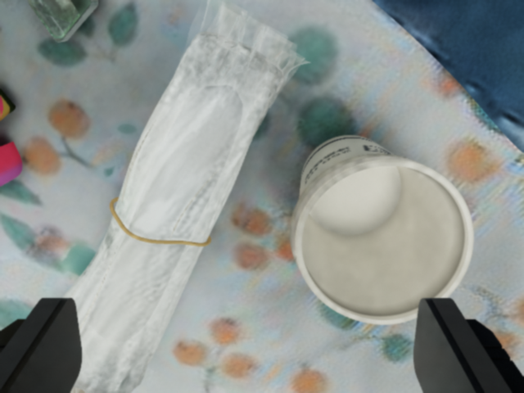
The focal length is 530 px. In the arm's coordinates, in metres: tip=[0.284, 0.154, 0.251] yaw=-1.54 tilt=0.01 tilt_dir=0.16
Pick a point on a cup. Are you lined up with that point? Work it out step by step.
Cup: at (374, 247)
Where the gripper would land: (256, 148)
Offset right in the picture ≈ 0.065 m
Offset up in the picture ≈ -0.046 m
Picture right, in the arm's axes = (cos(yaw), sin(yaw)) = (cos(-1.54), sin(-1.54)) = (0.031, -1.000)
Picture up, in the arm's axes = (-sin(yaw), cos(yaw)) = (1.000, 0.031)
Move = offset right × picture right + offset up × picture up = 0.065 × (0.031, -1.000) + (-0.046) × (1.000, 0.031) = (-0.044, -0.066) m
Goal = tip + move = (0.284, 0.154) + (-0.044, -0.066) = (0.240, 0.088) m
Distance to move = √((-0.044)² + (-0.066)²) = 0.079 m
Lined up (within 0.02 m)? 0.079 ≥ 0.02, so no
